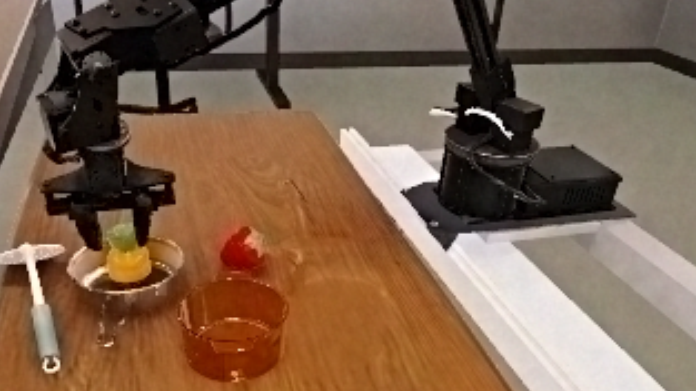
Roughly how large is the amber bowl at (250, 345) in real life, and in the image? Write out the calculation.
Physical size ≈ 7.6 cm
Edges: (180, 326), (286, 326)
Size in the image = 286 − 180 = 106 px
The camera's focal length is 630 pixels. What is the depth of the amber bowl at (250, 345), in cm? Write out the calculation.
Distance = focal length × physical size ÷ size in the image = 630 × 7.6 ÷ 106 = 45.2 cm
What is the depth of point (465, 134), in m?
0.67
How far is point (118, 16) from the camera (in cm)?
40.2
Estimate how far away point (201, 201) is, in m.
0.71
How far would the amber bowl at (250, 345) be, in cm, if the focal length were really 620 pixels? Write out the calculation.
Distance = focal length × physical size ÷ size in the image = 620 × 7.6 ÷ 106 = 44.5 cm
